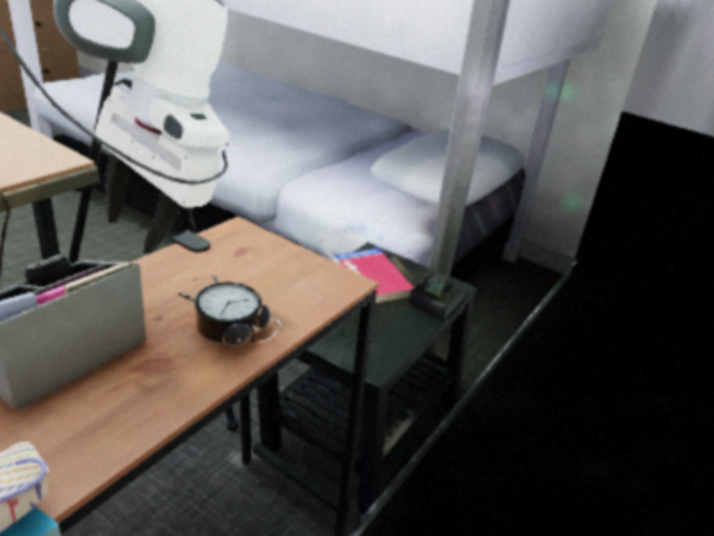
What's the camera depth reading for the grey box at pixel (84, 323)? 2.6 ft
How far into the scene is the black alarm clock at pixel (230, 323), counting from the camera? 2.8 ft
I want the one farther from the camera, the spot at (355, 435) or the spot at (510, 159). the spot at (510, 159)
Tell me the distance from the viewpoint to the spot at (584, 118). 7.5 ft
distance from the spot at (355, 435) to the grey box at pixel (84, 323)? 2.1 ft
Need depth of the spot at (303, 278) from the camera. 3.5 ft
Range to the spot at (145, 130)? 2.5 ft
Any idea how far the spot at (510, 159) is from the black alarm clock at pixel (230, 323)? 5.3 ft
